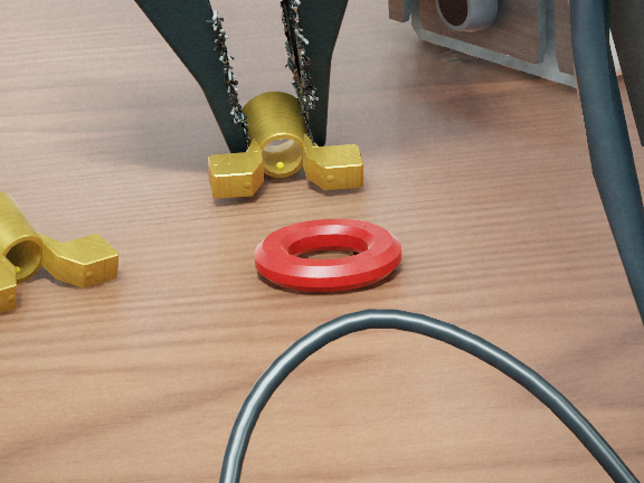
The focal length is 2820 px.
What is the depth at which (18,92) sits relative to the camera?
2.893ft

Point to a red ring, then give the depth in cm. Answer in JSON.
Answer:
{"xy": [362, 270], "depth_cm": 71.1}

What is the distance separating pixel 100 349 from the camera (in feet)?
2.25

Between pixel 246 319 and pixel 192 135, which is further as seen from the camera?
pixel 192 135

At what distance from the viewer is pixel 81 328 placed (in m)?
0.70

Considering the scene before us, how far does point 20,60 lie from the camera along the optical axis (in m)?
0.91

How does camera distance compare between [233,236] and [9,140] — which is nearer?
[233,236]

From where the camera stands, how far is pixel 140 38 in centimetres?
92.9

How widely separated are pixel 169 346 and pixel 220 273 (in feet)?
0.16

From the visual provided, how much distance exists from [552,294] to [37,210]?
0.16 m

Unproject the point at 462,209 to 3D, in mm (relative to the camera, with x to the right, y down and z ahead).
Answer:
(38, -9, 765)

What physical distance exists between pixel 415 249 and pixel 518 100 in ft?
0.41

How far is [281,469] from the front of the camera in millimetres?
620

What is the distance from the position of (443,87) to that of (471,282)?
159 mm

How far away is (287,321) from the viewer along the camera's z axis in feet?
2.29

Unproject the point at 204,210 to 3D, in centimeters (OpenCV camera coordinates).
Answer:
(-3.2, -0.8, 77.4)

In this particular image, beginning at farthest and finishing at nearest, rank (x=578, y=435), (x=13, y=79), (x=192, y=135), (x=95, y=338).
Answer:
(x=13, y=79) → (x=192, y=135) → (x=95, y=338) → (x=578, y=435)

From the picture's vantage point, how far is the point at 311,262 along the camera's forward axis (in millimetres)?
713

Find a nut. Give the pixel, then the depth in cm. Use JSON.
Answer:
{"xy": [225, 170], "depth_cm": 77.3}
